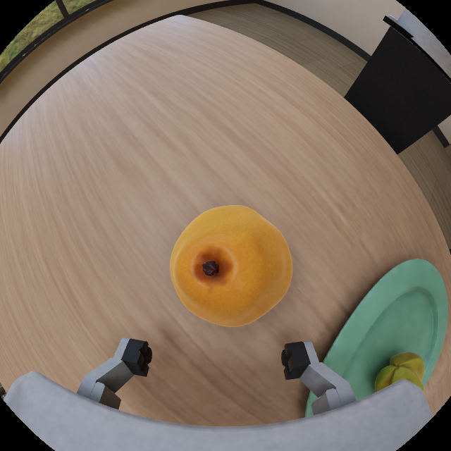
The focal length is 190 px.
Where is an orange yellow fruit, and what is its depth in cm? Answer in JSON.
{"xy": [218, 285], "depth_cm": 6.6}
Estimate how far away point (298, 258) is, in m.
0.147
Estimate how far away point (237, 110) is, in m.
0.174
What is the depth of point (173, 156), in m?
0.162
